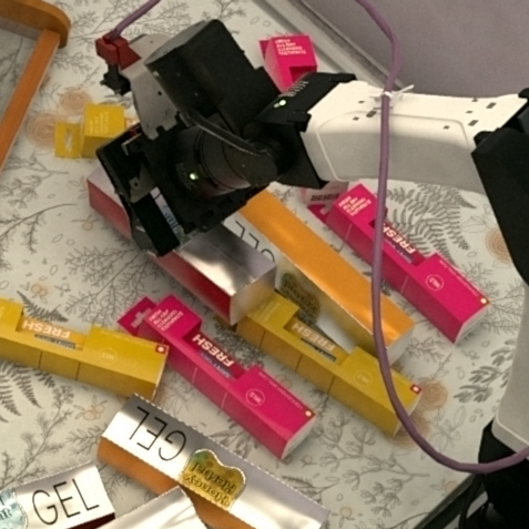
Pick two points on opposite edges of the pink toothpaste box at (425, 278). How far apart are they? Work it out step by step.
Real size ~ 4.8 cm
Endpoints: (406, 300), (444, 259)
Size in pixels = sqrt((444 - 406)**2 + (300 - 259)**2) = 56 px
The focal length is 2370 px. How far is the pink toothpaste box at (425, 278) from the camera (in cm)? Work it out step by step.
Depth = focal length * real size / size in pixels = 2370 * 4.8 / 56 = 203.1 cm
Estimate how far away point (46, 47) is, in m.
2.064
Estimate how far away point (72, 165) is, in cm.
203.2
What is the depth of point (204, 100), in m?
1.770
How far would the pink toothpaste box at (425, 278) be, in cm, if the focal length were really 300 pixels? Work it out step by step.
Depth = focal length * real size / size in pixels = 300 * 4.8 / 56 = 25.7 cm
